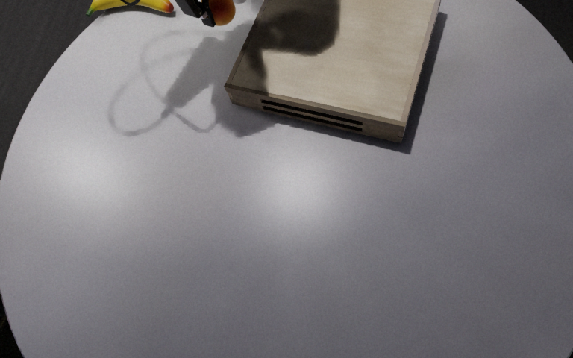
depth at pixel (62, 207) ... 72.7 cm
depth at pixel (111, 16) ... 89.2 cm
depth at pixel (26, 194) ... 74.8 cm
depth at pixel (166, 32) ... 85.2 cm
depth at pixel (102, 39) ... 86.9 cm
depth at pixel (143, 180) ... 72.7 cm
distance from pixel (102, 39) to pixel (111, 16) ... 6.0 cm
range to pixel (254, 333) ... 60.4 cm
